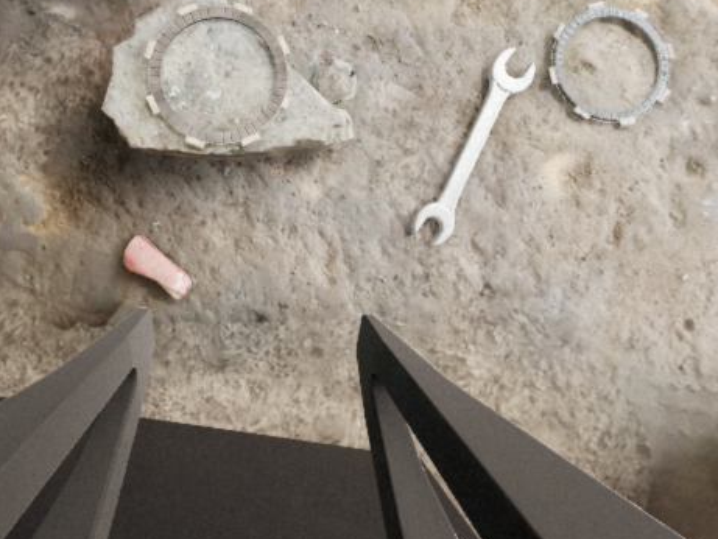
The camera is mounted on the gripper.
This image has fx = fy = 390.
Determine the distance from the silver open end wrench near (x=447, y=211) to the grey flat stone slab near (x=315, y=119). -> approximately 15.9 centimeters
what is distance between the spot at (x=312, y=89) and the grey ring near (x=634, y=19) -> approximately 33.8 centimeters
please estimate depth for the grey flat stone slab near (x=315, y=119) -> approximately 31.2 centimeters
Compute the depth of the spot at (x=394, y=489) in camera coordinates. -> approximately 9.5 centimeters
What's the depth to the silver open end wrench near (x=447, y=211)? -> approximately 39.9 centimeters
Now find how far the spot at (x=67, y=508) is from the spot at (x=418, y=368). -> approximately 7.4 centimeters
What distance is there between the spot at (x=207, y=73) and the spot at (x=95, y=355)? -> approximately 28.2 centimeters
